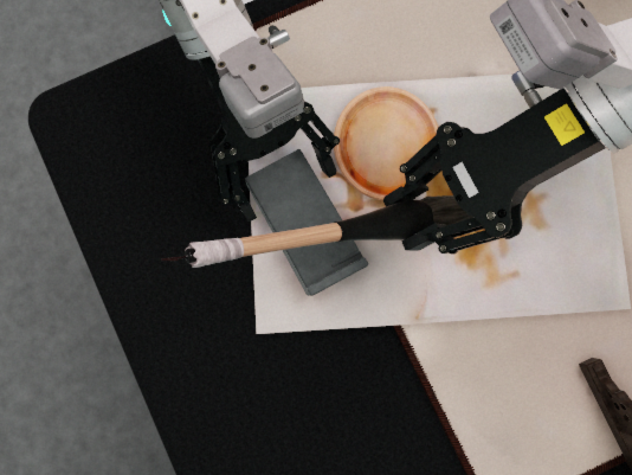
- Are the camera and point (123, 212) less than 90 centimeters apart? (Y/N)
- Y
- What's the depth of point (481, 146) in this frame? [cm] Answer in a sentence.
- Point (481, 146) sits about 47.9 centimeters away.
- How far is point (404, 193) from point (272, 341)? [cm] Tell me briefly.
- Best guess: 20.4 centimeters.
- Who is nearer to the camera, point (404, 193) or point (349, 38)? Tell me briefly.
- Point (404, 193), it seems.
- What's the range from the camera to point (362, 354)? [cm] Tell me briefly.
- Roughly 63.9 centimeters.
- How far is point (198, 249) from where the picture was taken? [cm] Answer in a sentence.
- I'd estimate 42.2 centimeters.
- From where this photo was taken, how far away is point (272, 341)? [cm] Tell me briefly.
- 63.1 centimeters from the camera.
